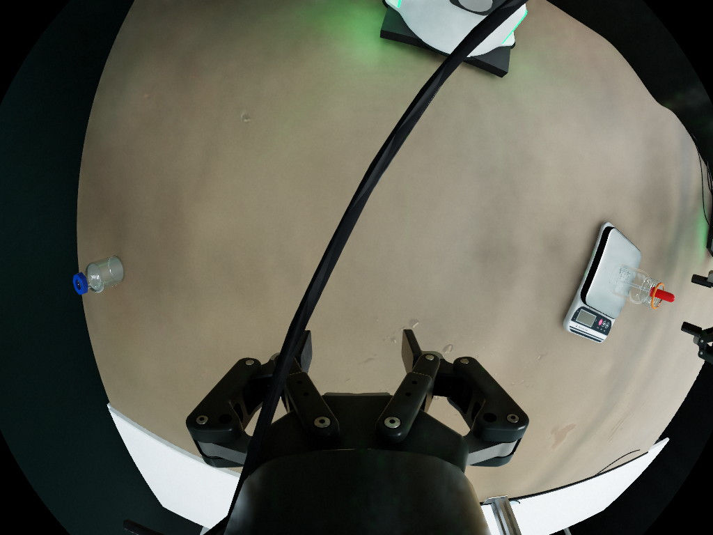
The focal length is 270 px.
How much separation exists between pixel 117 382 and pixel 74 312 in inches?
8.25

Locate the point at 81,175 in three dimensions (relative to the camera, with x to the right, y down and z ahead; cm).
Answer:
(-57.0, -19.1, 32.6)

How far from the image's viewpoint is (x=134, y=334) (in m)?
0.406

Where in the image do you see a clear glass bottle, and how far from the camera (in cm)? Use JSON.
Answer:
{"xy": [622, 278], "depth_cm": 28.4}

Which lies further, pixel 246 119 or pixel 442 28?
pixel 246 119

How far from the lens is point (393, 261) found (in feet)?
1.161

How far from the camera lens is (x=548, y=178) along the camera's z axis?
1.033ft

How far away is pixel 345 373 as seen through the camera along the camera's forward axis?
40.0cm

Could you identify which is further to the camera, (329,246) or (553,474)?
(553,474)

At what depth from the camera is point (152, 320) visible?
1.293 ft

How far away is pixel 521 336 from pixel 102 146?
0.833 m

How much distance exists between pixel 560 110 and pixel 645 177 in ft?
0.893

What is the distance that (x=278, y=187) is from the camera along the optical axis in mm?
334

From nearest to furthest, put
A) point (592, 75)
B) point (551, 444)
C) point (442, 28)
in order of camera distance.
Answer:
point (442, 28), point (592, 75), point (551, 444)

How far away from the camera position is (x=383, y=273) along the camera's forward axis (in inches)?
14.11

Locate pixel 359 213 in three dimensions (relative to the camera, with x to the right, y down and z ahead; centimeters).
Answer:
(0.1, -1.6, 8.0)

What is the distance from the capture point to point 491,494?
512mm

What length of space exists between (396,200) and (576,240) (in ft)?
1.017

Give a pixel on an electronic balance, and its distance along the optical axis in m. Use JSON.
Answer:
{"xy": [597, 321], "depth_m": 0.345}
